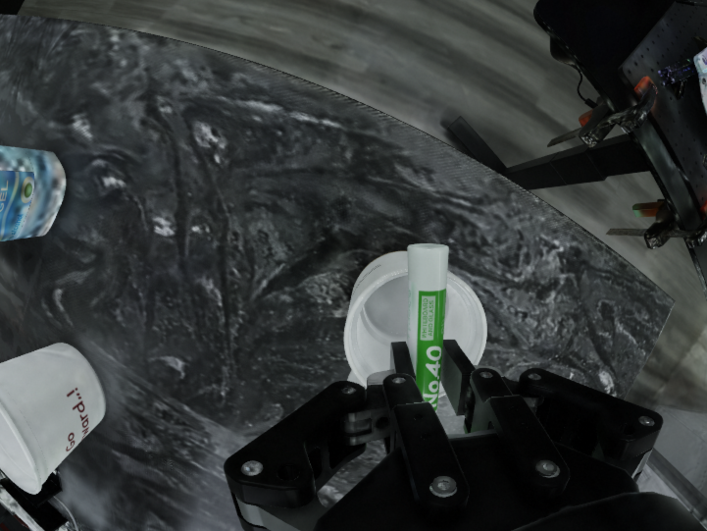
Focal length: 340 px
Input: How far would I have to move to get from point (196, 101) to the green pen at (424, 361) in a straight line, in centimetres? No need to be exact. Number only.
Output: 31
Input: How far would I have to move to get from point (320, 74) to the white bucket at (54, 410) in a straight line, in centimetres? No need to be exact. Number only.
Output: 132
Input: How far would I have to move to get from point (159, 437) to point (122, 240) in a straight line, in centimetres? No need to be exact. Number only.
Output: 25
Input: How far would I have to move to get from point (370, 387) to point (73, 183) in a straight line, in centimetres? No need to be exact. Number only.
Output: 42
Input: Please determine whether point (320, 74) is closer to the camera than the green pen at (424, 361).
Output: nope
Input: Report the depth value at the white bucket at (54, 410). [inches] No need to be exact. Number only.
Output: 10
